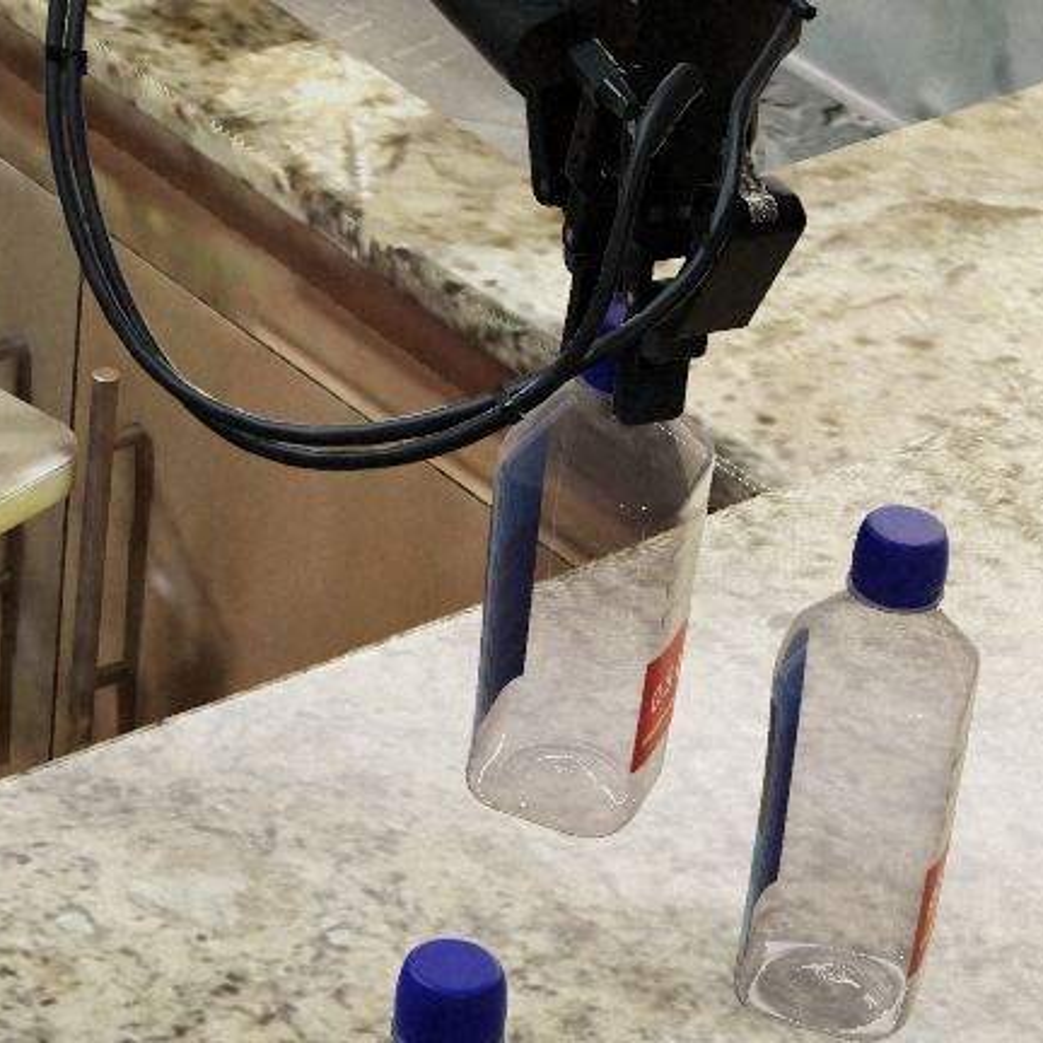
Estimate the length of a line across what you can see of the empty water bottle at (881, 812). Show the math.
Real size ~ 6.3 cm
Edge pixels: (760, 790), (953, 825)
Size in pixels = sqrt((953 - 760)**2 + (825 - 790)**2) = 196 px
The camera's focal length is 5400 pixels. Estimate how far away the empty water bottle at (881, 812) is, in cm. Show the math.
Depth = focal length * real size / size in pixels = 5400 * 6.3 / 196 = 173.6 cm
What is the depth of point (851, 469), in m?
2.074
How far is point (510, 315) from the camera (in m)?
2.148
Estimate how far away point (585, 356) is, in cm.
148.9
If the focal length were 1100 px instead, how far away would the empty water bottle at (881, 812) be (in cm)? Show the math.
Depth = focal length * real size / size in pixels = 1100 * 6.3 / 196 = 35.4 cm
